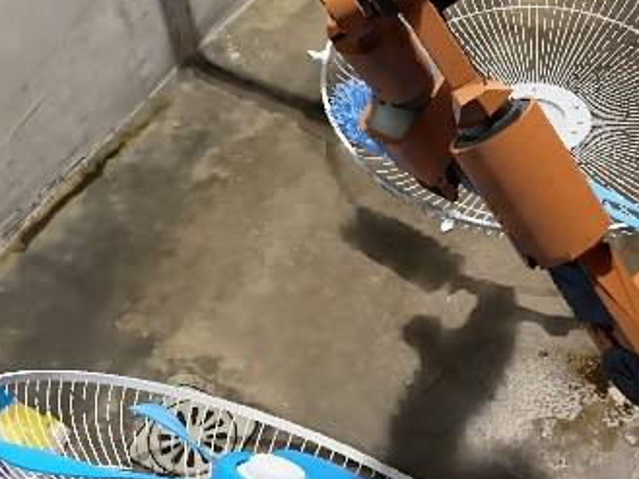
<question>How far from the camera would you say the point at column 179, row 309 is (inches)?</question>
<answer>Approximately 45.5 inches.</answer>
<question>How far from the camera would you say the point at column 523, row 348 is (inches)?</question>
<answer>Approximately 43.7 inches.</answer>
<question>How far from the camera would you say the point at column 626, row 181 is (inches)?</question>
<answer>Approximately 48.5 inches.</answer>
